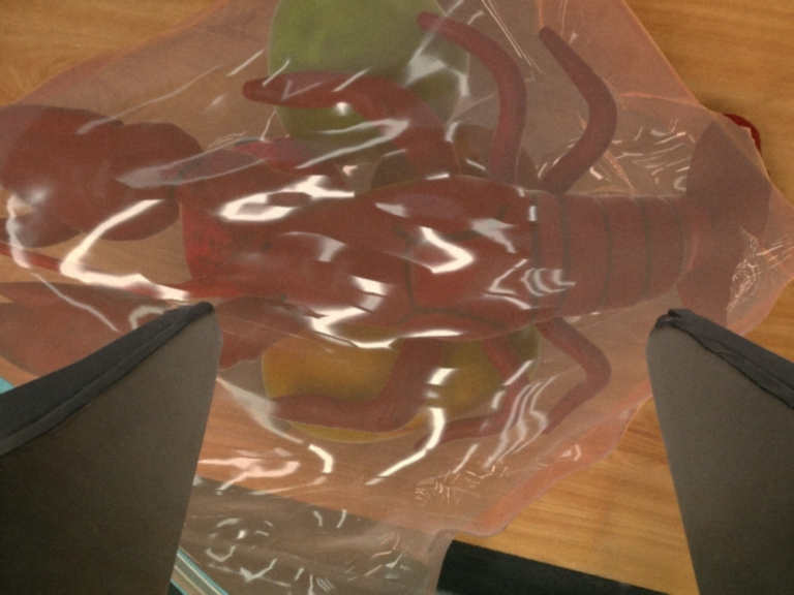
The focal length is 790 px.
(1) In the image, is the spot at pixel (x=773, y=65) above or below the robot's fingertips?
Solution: above
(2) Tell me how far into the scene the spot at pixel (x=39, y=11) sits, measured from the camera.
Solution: 344 mm
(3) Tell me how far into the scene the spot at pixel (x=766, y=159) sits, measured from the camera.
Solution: 309 mm
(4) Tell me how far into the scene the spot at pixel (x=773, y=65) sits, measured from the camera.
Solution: 303 mm
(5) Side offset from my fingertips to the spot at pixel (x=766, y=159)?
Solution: 137 mm right
